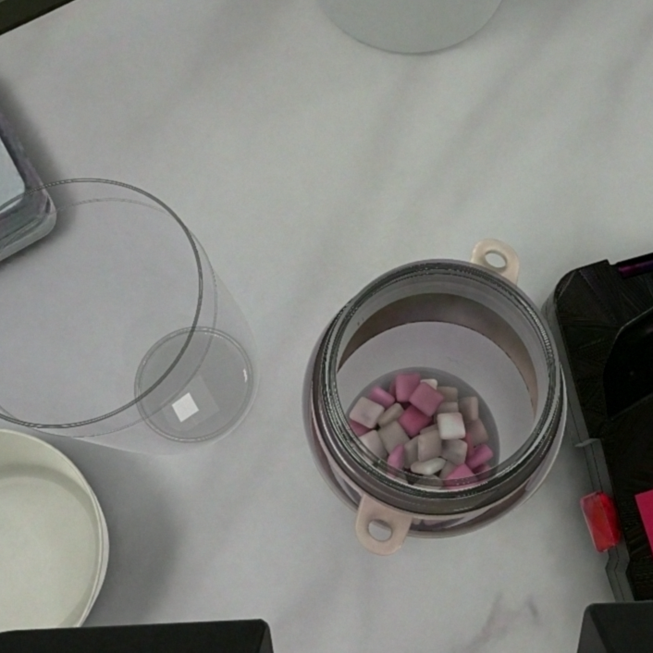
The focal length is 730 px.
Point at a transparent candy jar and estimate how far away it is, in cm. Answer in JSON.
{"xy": [411, 334], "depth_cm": 31.3}
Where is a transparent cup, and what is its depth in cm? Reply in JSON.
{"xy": [38, 341], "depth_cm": 29.8}
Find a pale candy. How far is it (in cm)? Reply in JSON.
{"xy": [368, 412], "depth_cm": 36.3}
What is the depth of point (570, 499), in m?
0.372
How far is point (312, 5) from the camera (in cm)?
45.5
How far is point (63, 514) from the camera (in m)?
0.357
